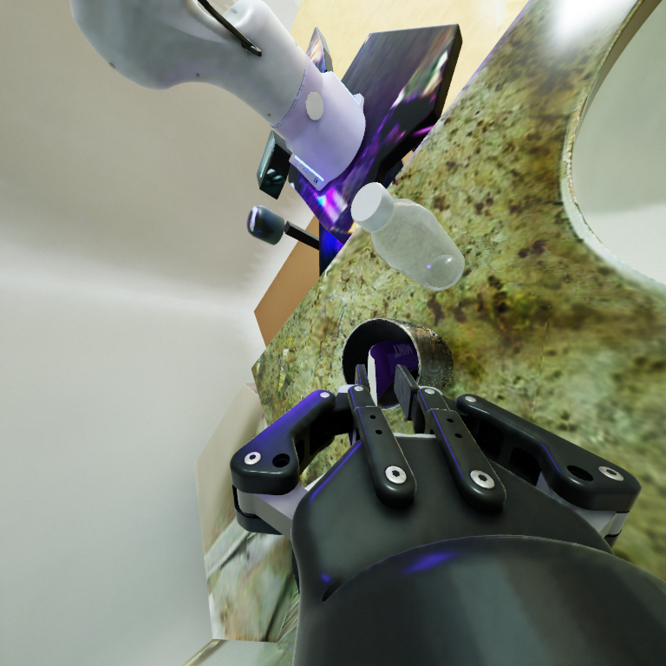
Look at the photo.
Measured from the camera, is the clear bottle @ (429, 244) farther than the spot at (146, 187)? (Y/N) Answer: N
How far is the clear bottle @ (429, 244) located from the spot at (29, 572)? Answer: 149.6 centimetres
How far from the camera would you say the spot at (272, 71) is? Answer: 33.0 centimetres
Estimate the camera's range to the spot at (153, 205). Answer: 130.8 centimetres
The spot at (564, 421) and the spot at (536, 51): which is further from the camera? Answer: the spot at (536, 51)
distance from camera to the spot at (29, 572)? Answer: 73.9 centimetres
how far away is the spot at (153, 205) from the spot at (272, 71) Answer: 141.6 centimetres
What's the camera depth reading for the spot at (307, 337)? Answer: 42.4 centimetres
